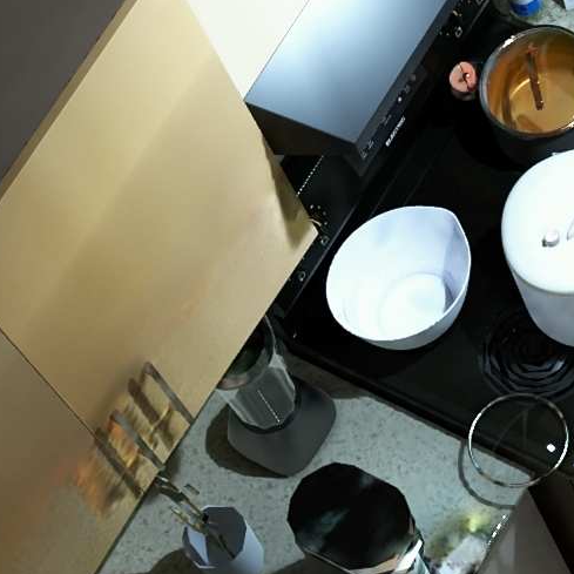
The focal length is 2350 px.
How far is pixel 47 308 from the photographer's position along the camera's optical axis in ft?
10.39

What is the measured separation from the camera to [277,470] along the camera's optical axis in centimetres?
420.0

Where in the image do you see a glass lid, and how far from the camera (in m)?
(519, 446), 4.037 m

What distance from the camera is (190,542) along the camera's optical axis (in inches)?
161.81

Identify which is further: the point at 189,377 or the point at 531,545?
the point at 531,545

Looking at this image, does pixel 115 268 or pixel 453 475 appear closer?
pixel 115 268

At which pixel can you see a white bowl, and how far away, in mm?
(372, 277), 4241 mm

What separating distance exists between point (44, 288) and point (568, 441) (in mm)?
1234

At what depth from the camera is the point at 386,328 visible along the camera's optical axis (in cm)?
422.7

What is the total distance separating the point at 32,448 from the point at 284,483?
1001mm

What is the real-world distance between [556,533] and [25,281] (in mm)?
1695

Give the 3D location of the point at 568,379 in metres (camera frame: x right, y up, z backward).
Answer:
(0.489, -0.161, -4.093)

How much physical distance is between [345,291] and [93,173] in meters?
1.14

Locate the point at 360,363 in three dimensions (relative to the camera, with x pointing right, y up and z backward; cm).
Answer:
(13.3, -13.7, -421.9)

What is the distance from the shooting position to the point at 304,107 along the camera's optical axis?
343.6 centimetres

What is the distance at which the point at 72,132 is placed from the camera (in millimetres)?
3051

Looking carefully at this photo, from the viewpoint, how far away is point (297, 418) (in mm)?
4142

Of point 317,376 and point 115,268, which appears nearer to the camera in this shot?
point 115,268

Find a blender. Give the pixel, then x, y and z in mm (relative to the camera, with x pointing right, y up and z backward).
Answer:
[295, 451], at (14, -291, -4166)

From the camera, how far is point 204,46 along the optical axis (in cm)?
323.9
